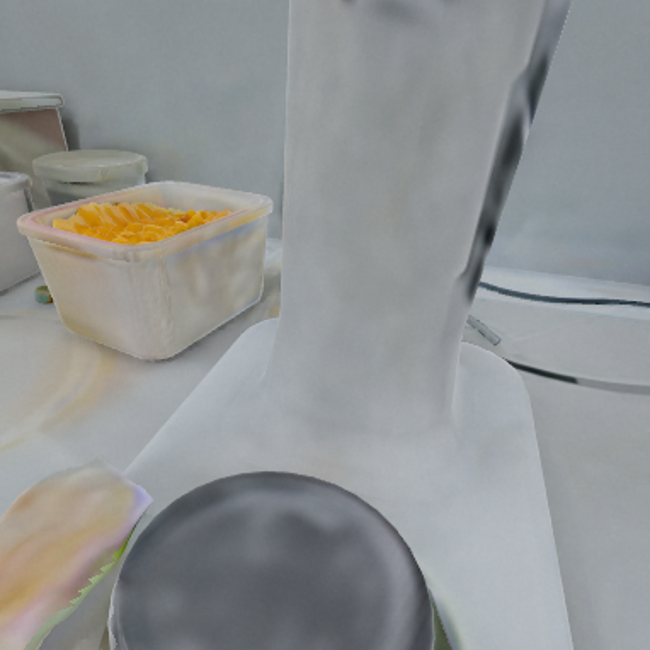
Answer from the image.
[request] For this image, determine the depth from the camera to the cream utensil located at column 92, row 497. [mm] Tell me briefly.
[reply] Around 144 mm.
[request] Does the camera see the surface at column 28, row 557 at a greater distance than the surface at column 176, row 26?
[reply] no
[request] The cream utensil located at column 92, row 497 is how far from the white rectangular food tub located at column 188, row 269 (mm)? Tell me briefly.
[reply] Close to 261 mm.
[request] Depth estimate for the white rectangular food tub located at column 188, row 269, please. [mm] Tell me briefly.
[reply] About 382 mm.
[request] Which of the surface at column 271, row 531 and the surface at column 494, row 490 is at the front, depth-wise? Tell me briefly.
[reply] the surface at column 271, row 531
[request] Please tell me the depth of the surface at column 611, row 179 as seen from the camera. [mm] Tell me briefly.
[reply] Estimated at 621 mm.
